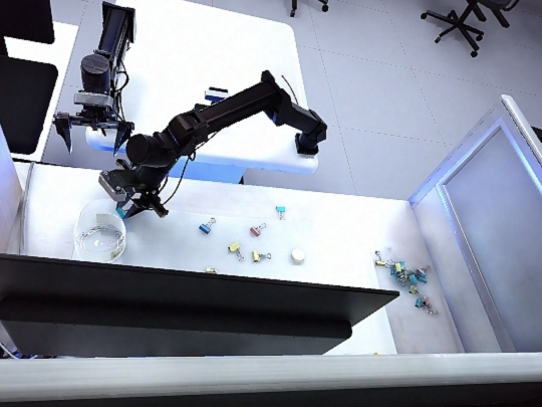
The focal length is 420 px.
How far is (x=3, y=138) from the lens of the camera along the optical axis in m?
0.879

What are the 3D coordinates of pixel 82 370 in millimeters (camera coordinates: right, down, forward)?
(-194, 172, 441)

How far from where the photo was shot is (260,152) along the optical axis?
1.309 meters

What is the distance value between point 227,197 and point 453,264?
654 millimetres

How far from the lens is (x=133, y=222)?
39.29 inches

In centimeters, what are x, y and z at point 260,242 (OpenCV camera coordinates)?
(-2.6, 9.8, 106.4)

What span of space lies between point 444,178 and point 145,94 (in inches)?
36.77

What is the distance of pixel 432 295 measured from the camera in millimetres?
1179

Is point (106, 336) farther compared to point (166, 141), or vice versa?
point (166, 141)

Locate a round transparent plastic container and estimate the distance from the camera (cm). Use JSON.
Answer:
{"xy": [105, 244], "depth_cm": 94.1}

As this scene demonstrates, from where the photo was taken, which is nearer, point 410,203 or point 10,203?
point 10,203

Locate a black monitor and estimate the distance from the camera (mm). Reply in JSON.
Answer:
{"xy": [206, 317], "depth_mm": 613}

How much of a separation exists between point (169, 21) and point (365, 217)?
3.302 feet

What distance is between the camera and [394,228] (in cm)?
129.4

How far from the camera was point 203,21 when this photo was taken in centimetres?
161.8

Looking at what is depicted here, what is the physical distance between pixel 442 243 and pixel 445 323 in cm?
22.2

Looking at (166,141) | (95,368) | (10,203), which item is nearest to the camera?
(95,368)

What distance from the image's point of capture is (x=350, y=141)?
2.650 meters

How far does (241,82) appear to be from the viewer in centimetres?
147.4
